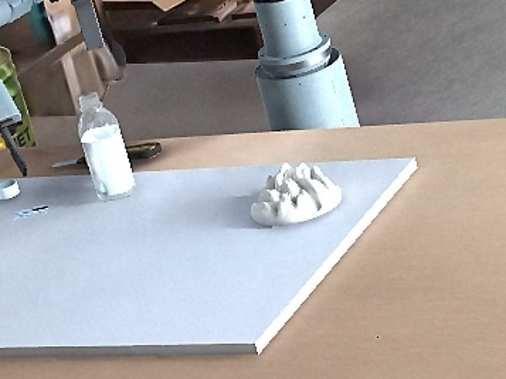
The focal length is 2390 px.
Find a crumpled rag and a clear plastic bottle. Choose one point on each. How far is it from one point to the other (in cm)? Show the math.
Crumpled rag: at (294, 198), depth ~ 381.6 cm
Clear plastic bottle: at (107, 139), depth ~ 402.0 cm
Offset in the image plane ~ 34.0 cm
Depth offset = 402.0 - 381.6 = 20.4 cm
Total distance = sqrt(offset in the image plane**2 + depth offset**2) = sqrt(34.0**2 + 20.4**2) = 39.7 cm
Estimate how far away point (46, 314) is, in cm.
369.0
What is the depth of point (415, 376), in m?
3.263
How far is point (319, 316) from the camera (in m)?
3.509
